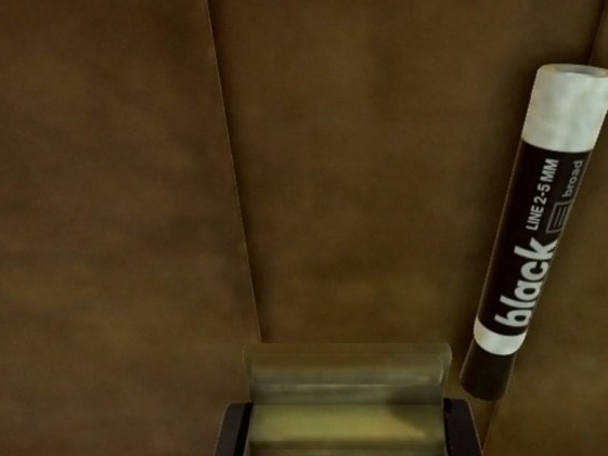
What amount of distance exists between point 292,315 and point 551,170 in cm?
9.9

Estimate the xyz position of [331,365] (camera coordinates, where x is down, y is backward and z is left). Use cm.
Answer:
(2.8, -8.6, -0.6)

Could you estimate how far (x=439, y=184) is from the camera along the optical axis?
14.0 centimetres

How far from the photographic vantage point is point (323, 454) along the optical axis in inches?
3.51

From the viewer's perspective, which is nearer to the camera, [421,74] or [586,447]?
[421,74]

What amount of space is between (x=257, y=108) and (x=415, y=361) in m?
0.08

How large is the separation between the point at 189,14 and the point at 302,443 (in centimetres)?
10.3

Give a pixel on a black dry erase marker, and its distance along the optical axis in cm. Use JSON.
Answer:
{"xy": [508, 287], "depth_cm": 13.4}

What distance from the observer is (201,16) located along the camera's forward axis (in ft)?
0.38

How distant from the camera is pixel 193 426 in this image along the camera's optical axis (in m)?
0.19

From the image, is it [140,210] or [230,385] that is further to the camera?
[230,385]

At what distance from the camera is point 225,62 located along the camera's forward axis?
0.408 feet

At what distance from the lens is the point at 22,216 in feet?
0.47

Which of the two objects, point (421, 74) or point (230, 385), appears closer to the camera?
point (421, 74)

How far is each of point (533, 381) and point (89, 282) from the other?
177 mm

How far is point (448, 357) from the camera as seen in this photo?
86mm

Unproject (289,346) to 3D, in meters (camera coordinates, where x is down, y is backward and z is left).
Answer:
(0.025, -0.091, 0.002)

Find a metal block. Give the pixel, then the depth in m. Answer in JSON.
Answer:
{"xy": [318, 420], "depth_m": 0.093}

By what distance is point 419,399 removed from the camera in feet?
0.31
